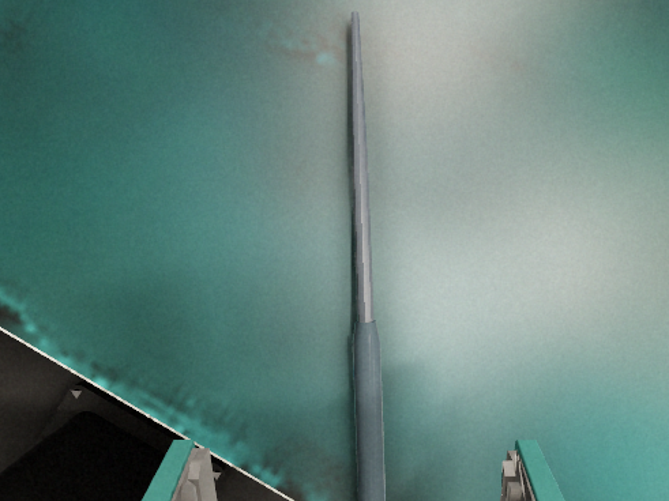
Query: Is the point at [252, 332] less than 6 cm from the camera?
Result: Nope.
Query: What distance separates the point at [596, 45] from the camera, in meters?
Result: Maybe 0.148 m.
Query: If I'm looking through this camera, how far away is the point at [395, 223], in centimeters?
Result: The camera is 15.0 cm from the point at [395, 223].
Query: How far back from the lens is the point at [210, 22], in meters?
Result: Close to 0.147 m.
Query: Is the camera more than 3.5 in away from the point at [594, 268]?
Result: Yep.
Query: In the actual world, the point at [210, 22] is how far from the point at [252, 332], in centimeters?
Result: They're about 8.3 cm apart.
